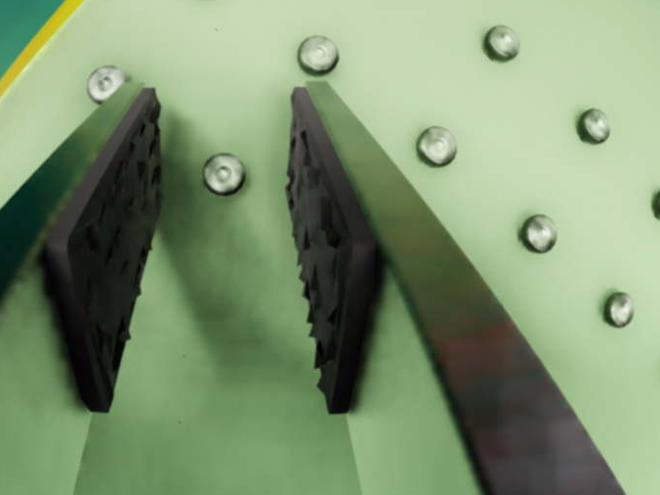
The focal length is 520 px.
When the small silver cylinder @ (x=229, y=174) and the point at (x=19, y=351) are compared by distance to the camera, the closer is the point at (x=19, y=351).
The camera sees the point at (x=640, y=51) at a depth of 12cm.
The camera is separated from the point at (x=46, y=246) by 4cm.
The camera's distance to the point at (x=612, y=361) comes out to 12cm.
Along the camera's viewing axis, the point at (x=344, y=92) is 11cm out.
